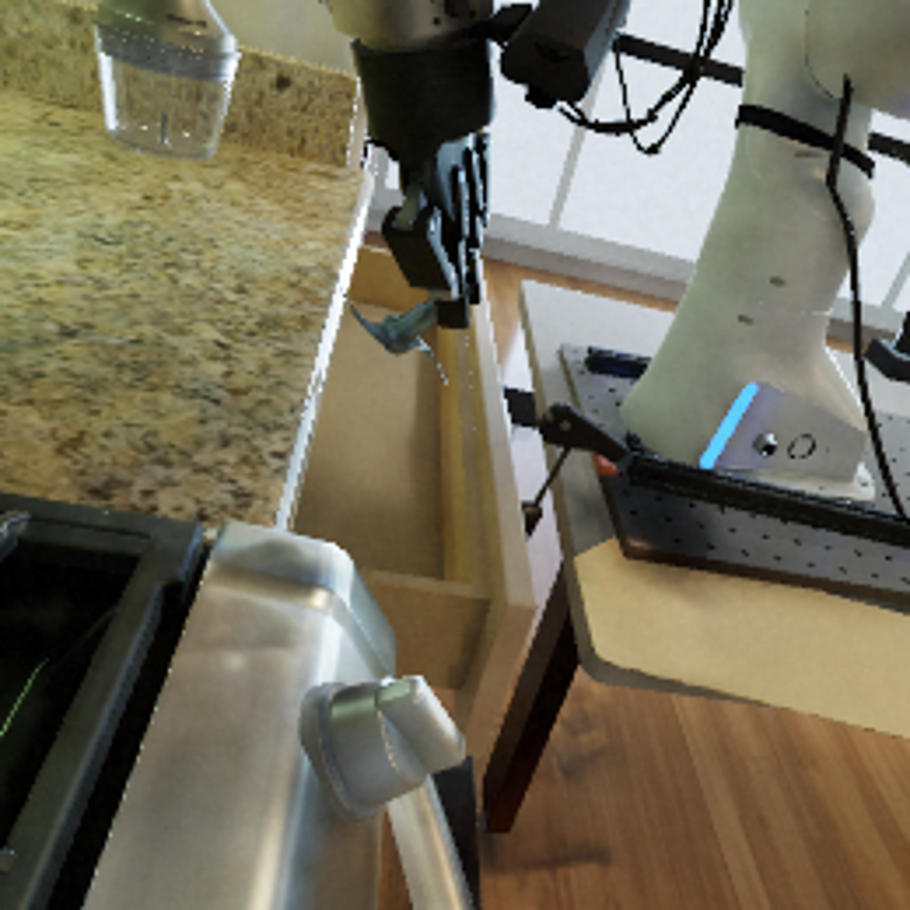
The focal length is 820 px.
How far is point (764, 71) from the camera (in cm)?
58.3
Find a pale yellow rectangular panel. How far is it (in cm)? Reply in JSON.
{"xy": [628, 631], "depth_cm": 48.8}
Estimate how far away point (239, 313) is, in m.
0.58
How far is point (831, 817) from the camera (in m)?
1.54
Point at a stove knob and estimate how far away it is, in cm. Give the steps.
Position in the image: (383, 733)
Opposite edges: (332, 761), (442, 707)
Apparent size = √((442 - 332)² + (761 - 707)²) = 123 px
Physical size ≈ 4.1 cm
Depth = focal length × physical size / apparent size = 820 × 4.1 / 123 = 27.3 cm
